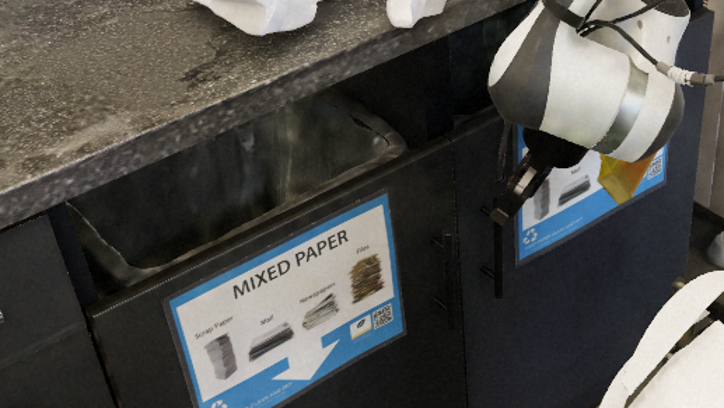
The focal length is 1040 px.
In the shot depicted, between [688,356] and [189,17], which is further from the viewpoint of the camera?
[189,17]

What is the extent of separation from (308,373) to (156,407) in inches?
7.79

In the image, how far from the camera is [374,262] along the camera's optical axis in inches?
48.27

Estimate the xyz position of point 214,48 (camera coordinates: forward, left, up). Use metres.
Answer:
(1.070, 0.151, 0.159)

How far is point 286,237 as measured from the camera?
1.127m

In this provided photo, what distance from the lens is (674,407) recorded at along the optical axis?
0.598 metres

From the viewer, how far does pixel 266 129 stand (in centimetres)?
151.2

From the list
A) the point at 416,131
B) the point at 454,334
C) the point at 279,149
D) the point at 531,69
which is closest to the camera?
the point at 531,69

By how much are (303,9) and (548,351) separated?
731mm

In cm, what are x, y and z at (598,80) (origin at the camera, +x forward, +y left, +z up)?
(95.0, -21.7, 11.3)

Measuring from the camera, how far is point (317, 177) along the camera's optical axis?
1439 mm

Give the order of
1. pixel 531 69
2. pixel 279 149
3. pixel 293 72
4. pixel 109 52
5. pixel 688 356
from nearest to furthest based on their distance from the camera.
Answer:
pixel 688 356
pixel 531 69
pixel 293 72
pixel 109 52
pixel 279 149

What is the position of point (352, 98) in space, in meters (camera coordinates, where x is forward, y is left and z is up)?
(1.340, 0.013, 0.135)

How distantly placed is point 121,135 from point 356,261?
35.7 centimetres

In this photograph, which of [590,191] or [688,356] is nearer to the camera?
[688,356]

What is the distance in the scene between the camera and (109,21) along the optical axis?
1.145m

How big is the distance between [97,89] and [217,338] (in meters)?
0.299

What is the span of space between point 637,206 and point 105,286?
2.556 ft

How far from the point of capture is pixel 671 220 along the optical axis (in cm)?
157.8

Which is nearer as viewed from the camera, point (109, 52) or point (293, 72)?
point (293, 72)

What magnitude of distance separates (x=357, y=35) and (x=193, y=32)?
178 mm

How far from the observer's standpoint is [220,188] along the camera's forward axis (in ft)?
5.069

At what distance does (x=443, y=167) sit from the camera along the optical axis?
1.224 metres
